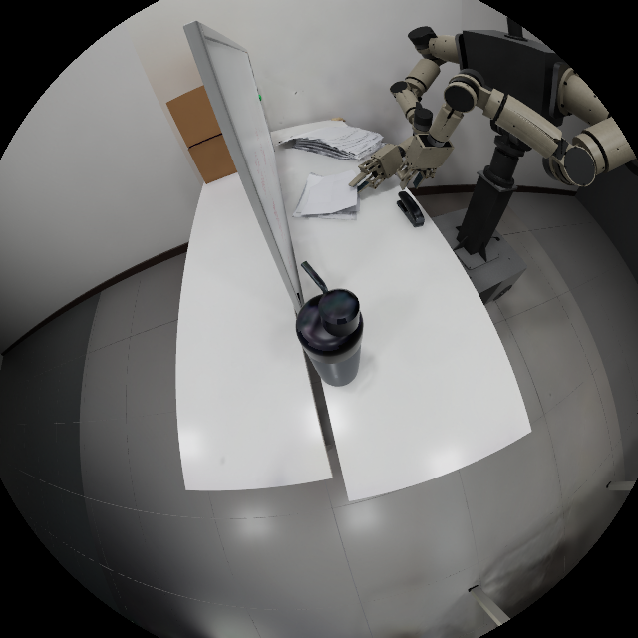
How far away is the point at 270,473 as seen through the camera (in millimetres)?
376

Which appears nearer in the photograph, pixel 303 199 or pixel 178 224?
pixel 303 199

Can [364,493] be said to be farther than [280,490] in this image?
No

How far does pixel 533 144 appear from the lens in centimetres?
22.5

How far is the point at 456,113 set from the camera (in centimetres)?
27.1

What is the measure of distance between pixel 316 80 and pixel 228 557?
8.140ft

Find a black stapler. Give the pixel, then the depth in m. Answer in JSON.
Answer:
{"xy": [410, 213], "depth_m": 0.583}

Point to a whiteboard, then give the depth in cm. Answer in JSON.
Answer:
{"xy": [220, 76], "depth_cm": 14.3}

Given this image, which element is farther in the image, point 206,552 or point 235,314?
point 206,552

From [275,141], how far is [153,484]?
6.494 feet

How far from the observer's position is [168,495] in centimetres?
92.2

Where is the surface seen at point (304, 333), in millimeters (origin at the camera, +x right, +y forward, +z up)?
(-16, 268, -16)

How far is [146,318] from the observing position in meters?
1.477

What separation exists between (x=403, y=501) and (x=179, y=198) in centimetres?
211.3

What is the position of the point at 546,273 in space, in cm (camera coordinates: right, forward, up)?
(166.1, 122.3, 33.1)

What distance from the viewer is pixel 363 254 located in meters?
0.571

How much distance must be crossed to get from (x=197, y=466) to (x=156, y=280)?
1735mm

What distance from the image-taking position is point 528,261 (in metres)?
1.286

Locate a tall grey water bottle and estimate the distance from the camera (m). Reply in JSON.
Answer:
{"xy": [329, 375], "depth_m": 0.354}

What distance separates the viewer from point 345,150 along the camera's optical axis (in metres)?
0.755
